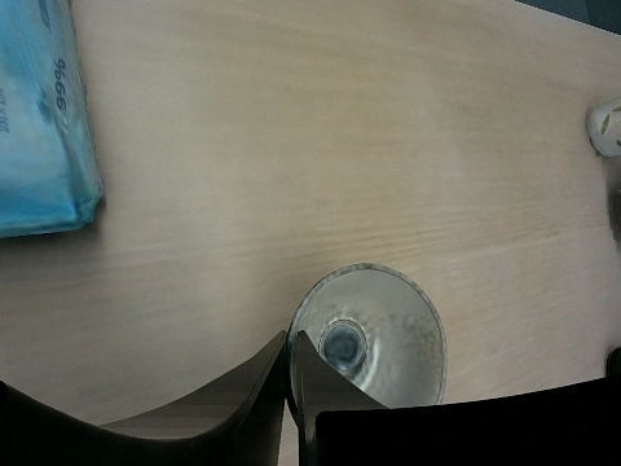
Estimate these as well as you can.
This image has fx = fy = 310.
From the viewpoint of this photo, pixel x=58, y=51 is 129 millimeters away.
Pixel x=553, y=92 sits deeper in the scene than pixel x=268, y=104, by 153 millimeters.
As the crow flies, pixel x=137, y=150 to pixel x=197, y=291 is 83 millimeters.
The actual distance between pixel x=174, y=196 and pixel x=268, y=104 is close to 86 millimeters.
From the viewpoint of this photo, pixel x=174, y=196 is 171 millimeters away.
